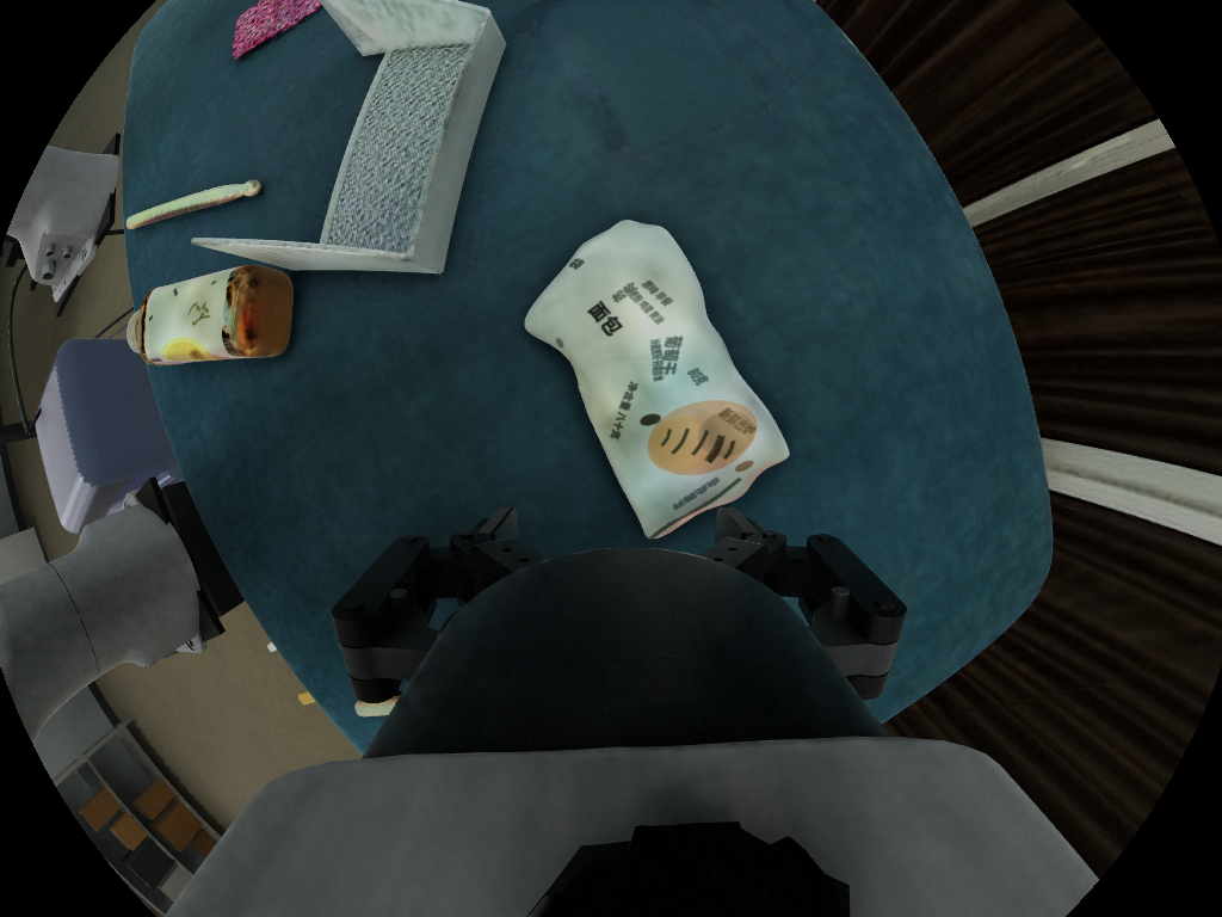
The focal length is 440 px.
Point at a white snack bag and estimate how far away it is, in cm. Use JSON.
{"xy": [625, 362], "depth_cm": 23.2}
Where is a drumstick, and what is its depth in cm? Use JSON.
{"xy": [230, 195], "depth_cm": 22.1}
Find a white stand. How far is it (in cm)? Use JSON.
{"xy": [419, 74], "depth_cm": 21.9}
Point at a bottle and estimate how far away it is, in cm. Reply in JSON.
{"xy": [233, 322], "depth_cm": 19.4}
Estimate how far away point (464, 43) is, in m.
0.214
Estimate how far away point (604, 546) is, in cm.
27.9
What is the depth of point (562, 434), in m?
0.267
